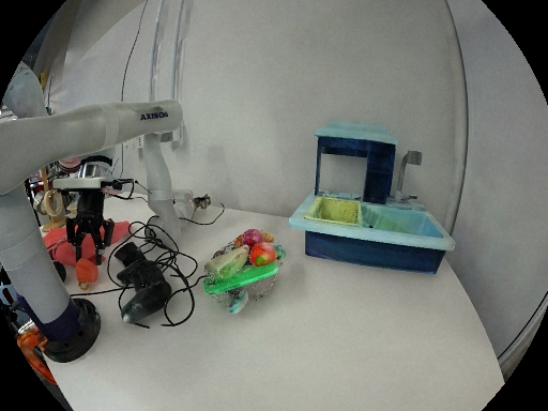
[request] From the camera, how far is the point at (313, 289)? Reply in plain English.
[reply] Around 37.0 centimeters.
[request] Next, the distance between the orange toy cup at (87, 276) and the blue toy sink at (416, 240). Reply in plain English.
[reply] 71.3 centimeters
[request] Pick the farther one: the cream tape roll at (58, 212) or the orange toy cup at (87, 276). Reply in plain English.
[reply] the cream tape roll
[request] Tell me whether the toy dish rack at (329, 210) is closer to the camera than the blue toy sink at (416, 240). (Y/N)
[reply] N.
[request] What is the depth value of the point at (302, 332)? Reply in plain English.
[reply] Approximately 27.3 centimeters.
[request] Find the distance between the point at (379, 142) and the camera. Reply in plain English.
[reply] Roughly 49.7 centimeters from the viewpoint.
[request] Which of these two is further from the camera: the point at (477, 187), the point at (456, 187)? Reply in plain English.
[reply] The point at (456, 187).
